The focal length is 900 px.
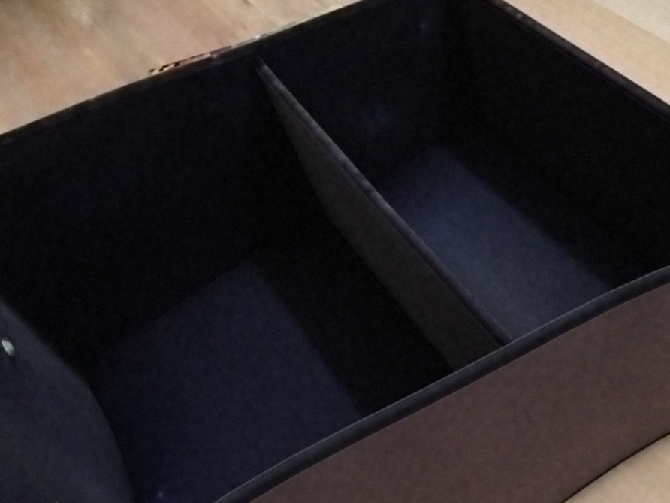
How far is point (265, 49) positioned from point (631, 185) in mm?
246

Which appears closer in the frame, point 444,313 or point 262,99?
point 444,313

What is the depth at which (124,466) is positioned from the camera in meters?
0.615

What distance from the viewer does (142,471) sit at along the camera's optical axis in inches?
24.06

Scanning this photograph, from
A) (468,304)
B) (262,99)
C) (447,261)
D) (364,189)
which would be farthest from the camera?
(447,261)

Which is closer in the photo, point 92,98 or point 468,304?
point 468,304

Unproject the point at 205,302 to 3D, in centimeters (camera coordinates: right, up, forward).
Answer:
(-9.8, -3.9, 68.4)

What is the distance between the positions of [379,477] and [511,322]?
227 millimetres

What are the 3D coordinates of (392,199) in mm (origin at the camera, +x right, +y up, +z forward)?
(44, 40, 691)

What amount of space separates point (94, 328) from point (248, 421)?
14.3 cm

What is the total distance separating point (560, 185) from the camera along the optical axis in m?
0.653

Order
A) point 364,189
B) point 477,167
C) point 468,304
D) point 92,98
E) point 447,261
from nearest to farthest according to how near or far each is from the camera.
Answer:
point 468,304 < point 364,189 < point 92,98 < point 447,261 < point 477,167

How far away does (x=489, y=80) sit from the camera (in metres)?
0.654

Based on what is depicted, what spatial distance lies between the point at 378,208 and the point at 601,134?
17.0 centimetres

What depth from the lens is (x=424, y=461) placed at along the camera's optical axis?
0.410 m

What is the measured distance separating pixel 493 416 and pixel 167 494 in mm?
271

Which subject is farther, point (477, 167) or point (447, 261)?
point (477, 167)

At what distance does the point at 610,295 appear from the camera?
0.404 metres

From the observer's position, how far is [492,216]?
25.76 inches

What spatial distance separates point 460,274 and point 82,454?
27.7 cm

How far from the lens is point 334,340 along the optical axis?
2.067 feet

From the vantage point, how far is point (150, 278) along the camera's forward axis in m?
0.659

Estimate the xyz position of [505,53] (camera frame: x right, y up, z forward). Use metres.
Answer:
(0.114, 0.132, 0.608)
